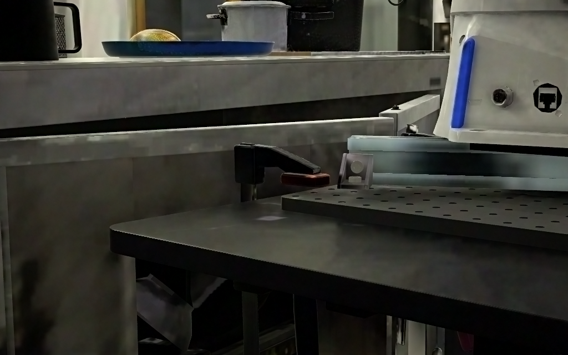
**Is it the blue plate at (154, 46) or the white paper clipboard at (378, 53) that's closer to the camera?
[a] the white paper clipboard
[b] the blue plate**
[b] the blue plate

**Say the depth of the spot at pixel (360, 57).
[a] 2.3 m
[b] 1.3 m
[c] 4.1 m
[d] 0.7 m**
[b] 1.3 m

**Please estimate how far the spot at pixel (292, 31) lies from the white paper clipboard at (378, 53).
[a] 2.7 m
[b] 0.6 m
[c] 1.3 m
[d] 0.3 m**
[d] 0.3 m

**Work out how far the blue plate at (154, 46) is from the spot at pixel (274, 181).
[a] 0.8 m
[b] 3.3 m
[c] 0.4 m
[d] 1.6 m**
[c] 0.4 m

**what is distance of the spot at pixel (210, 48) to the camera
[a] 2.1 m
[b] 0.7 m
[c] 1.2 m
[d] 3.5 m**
[c] 1.2 m

